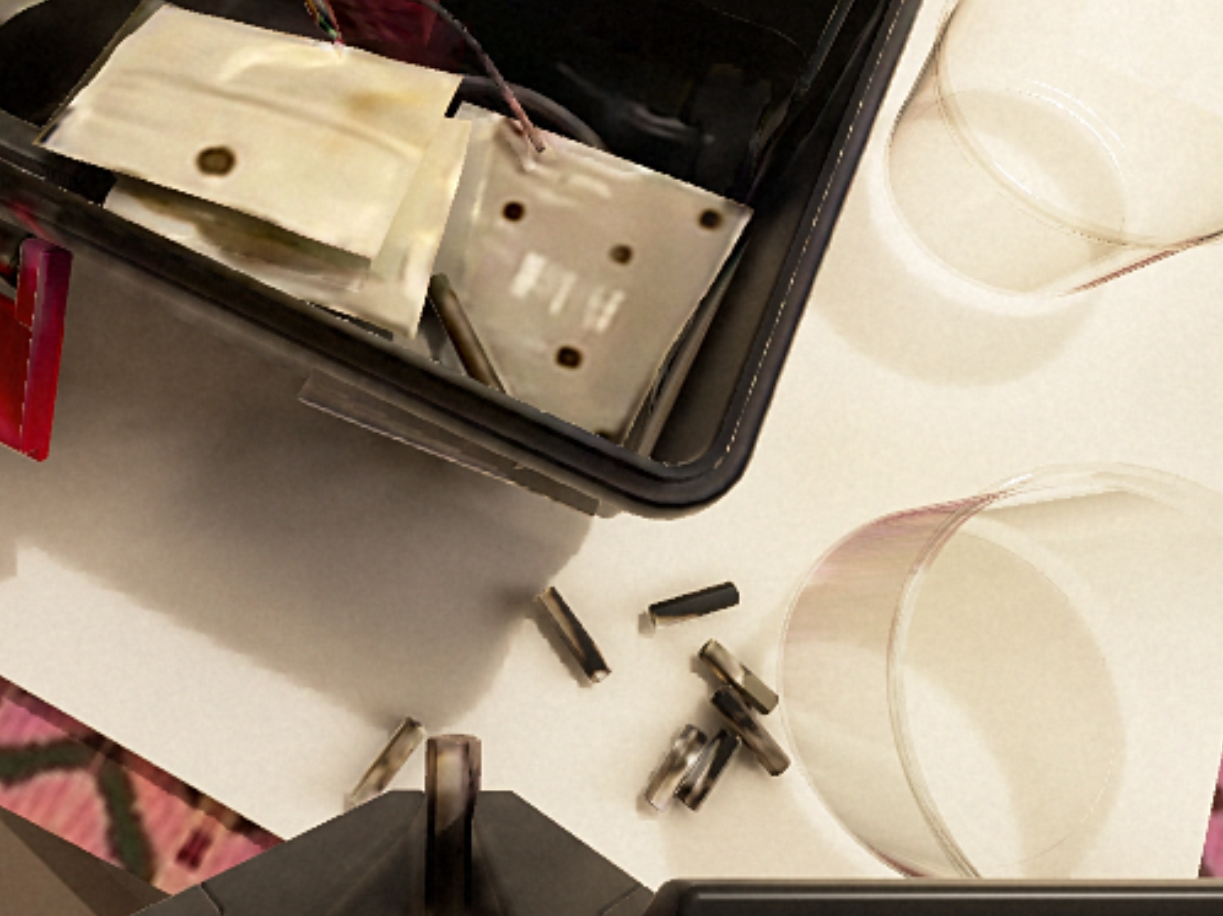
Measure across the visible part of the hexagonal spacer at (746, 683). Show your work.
Actual size ≈ 2.2 cm
Opposite edges: (704, 645), (774, 709)
Size in pixels = √((774 - 704)² + (709 - 645)²) = 95 px
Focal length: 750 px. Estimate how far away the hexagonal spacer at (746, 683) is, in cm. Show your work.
Distance = focal length · actual size / size in pixels = 750 · 2.2 / 95 = 17.4 cm
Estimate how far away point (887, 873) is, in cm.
18.1
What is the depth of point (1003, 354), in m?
0.218
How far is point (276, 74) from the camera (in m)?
0.167
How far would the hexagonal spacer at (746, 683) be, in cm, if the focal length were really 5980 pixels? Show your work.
Distance = focal length · actual size / size in pixels = 5980 · 2.2 / 95 = 138.5 cm
